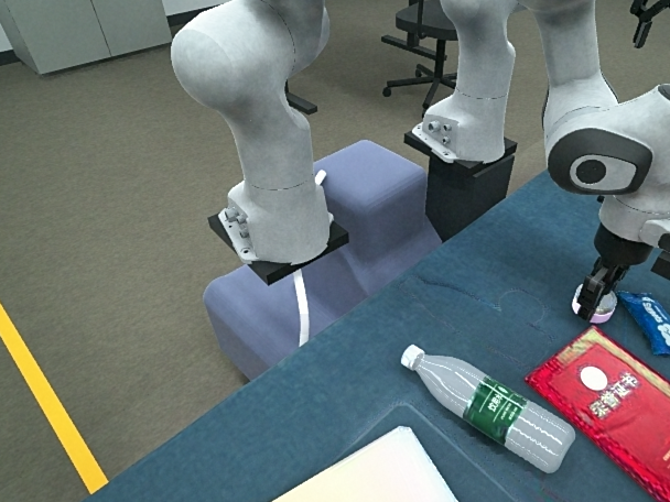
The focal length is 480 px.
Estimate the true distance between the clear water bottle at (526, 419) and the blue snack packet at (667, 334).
Approximately 12.2 inches.
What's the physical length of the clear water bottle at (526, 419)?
Estimated 8.2 inches.
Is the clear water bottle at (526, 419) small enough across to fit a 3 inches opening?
yes
